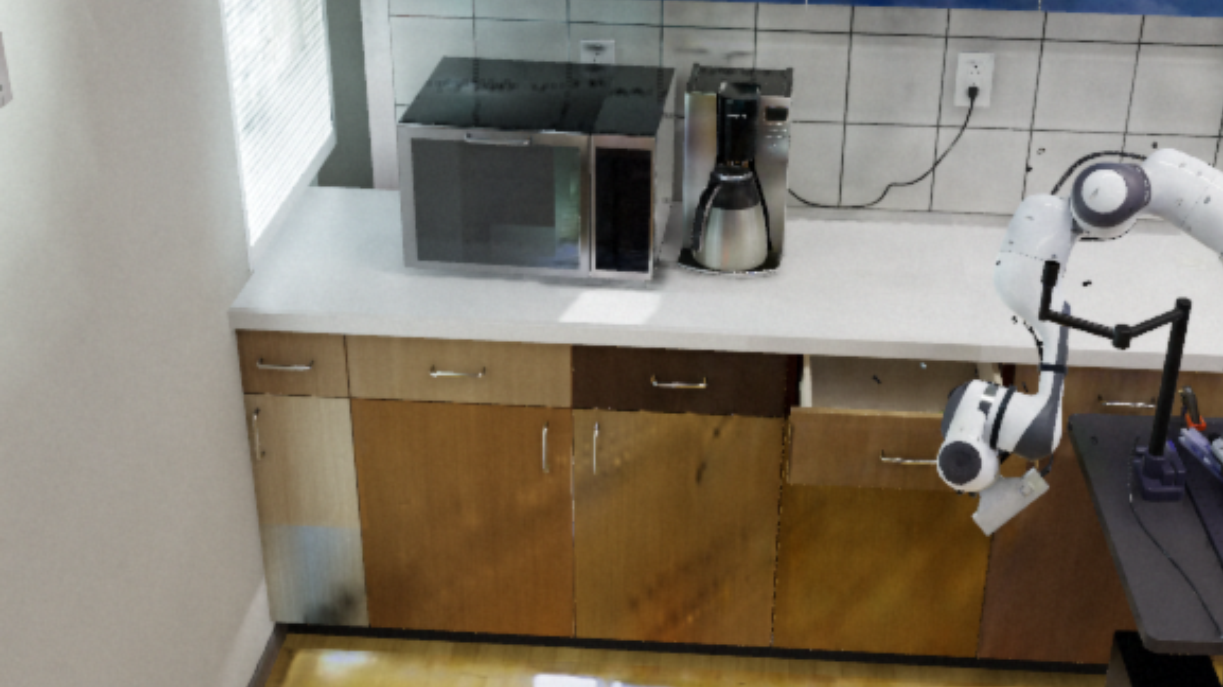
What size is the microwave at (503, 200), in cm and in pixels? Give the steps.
Physical span ≈ 37.4 cm
Edges: (400, 195), (588, 205)
Apparent span = √((588 − 400)² + (205 − 195)²) = 188 px
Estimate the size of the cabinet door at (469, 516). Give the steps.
Physical span ≈ 44.2 cm
Edges: (360, 516), (571, 516)
Apparent span = 571 − 360 = 211 px
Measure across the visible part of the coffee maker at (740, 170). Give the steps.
Physical span ≈ 21.4 cm
Edges: (682, 168), (788, 173)
Apparent span = √((788 − 682)² + (173 − 168)²) = 106 px
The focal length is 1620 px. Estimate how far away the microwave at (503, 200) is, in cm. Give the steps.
Depth = focal length × physical span / apparent span = 1620 × 37.4 / 188 = 322.3 cm
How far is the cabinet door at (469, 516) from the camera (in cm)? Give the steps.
Depth = focal length × physical span / apparent span = 1620 × 44.2 / 211 = 339.4 cm
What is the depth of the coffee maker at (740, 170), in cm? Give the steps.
Depth = focal length × physical span / apparent span = 1620 × 21.4 / 106 = 327.1 cm
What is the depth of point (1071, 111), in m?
3.495
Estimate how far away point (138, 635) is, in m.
2.740
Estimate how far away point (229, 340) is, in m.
3.148
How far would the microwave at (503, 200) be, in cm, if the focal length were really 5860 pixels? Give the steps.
Depth = focal length × physical span / apparent span = 5860 × 37.4 / 188 = 1165.8 cm
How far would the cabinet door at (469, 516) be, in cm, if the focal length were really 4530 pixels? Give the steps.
Depth = focal length × physical span / apparent span = 4530 × 44.2 / 211 = 948.9 cm
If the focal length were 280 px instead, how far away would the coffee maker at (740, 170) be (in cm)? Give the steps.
Depth = focal length × physical span / apparent span = 280 × 21.4 / 106 = 56.5 cm
